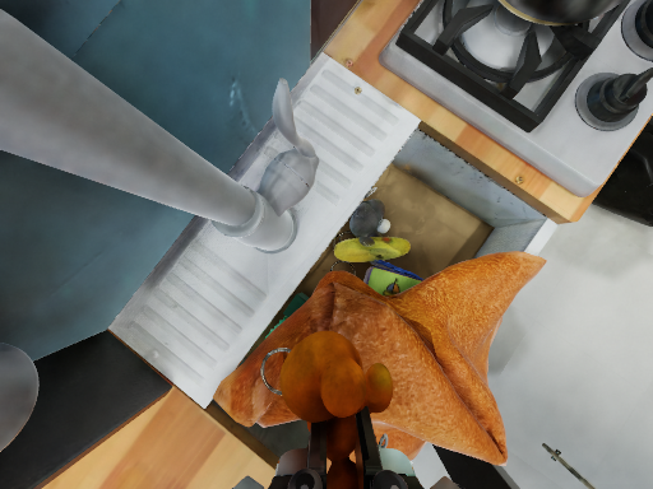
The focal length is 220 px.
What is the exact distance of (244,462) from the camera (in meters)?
0.190

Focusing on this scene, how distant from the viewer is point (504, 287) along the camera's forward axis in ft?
0.647

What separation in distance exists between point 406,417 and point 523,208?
216 mm

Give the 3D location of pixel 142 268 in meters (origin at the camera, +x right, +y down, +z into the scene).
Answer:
(-0.116, 0.015, 0.139)

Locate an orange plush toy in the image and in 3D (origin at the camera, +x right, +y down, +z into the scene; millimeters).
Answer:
[338,385], at (4, 52, 82)

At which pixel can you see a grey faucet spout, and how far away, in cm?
(115, 140), 4.6 cm

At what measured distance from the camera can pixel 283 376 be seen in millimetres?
102

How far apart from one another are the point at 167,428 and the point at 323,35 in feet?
1.223

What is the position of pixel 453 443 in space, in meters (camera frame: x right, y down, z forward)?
(0.086, 0.135, 0.150)

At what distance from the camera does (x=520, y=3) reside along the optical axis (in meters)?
0.158

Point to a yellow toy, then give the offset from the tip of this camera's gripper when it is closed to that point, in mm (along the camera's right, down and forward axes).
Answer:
(350, 252), offset (19, -84, 126)

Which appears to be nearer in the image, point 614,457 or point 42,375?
point 42,375

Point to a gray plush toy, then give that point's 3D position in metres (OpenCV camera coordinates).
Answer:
[370,213], at (0.049, -0.035, 0.246)

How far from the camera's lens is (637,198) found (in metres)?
0.667

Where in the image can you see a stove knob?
(617, 98)

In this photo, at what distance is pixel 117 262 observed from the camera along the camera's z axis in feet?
0.387

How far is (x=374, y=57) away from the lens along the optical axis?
209 millimetres

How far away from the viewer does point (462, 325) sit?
18.8 centimetres

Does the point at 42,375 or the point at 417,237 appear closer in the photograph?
the point at 42,375

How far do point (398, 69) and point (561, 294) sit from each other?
0.955 metres

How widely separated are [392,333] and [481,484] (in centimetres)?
46.3

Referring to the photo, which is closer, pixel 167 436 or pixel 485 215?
pixel 167 436

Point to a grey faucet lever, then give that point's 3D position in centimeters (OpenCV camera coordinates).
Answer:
[299,170], at (-1.8, -4.8, 14.3)
